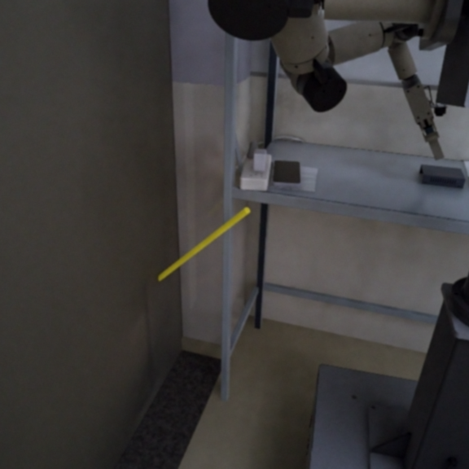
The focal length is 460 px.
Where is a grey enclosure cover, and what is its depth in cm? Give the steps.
Location: (453, 175)
Edge pixels: (423, 174), (465, 179)
Apparent size = sqrt((465 - 423)**2 + (179 - 174)**2) = 42 px
Real size ~ 9.6 cm
Depth = focal length * real size / apparent size = 460 * 9.6 / 42 = 105.1 cm
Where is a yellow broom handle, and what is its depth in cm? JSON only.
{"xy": [175, 266], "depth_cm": 123.6}
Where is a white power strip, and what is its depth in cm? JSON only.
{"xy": [261, 184], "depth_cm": 106.8}
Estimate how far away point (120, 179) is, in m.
1.009
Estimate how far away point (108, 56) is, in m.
0.889
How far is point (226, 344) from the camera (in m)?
1.324
